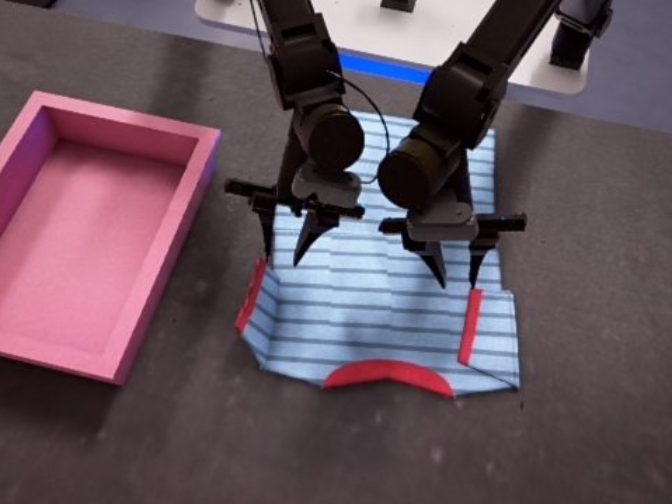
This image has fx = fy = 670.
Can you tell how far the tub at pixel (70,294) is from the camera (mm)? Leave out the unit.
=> 892
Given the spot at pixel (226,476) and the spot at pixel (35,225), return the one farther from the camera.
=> spot at pixel (35,225)
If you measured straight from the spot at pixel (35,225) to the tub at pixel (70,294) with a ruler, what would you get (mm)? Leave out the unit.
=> 125
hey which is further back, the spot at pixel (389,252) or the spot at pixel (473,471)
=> spot at pixel (389,252)
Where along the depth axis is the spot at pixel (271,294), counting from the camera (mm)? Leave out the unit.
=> 879
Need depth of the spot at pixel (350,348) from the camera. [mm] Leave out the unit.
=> 860
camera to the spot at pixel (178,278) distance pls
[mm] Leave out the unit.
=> 910
